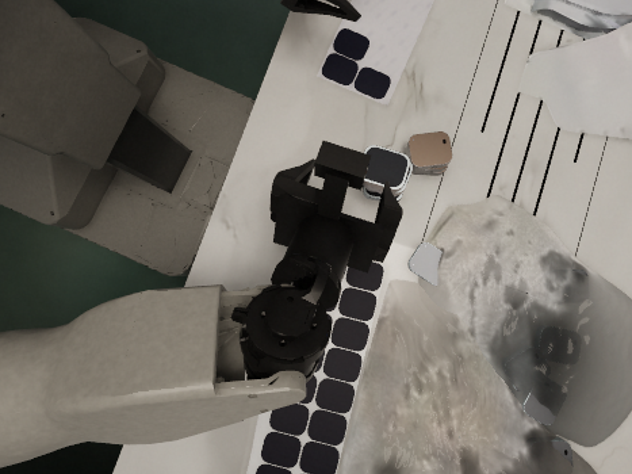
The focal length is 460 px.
- In terms of distance from the camera, does the spot at column 156, row 249 exceed the white paper sheet seen at column 617, row 73? Return JSON.
- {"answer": true}
- Estimate how far from the lens the translucent plastic bag seen at column 594, row 352 is. Report lengths in millimetres. Return JSON.
- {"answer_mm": 610}
- Give me the range from the camera to the spot at column 191, row 351. Report lengths in millimetres. Return JSON.
- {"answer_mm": 341}
- Taking depth into account, what's the distance between the white paper sheet seen at column 617, row 73 and the spot at column 53, row 39, in millimetres? Return JSON.
- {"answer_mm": 790}
- Which of the spot at column 367, row 103 and the spot at column 324, row 274 is the camera farther from? Return JSON.
- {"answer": "spot at column 367, row 103"}
- In the actual world, the translucent plastic bag seen at column 594, row 352 is how far from the spot at column 156, row 249, in millimetres? Return JSON.
- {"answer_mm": 981}
- Measure the straight-line distance from the spot at column 324, row 274 to the spot at column 42, row 98. Report lengths in millimetres. Return JSON.
- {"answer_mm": 526}
- Depth estimate for the spot at column 53, row 39, please. Report lengths in millimetres. Return JSON.
- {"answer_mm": 635}
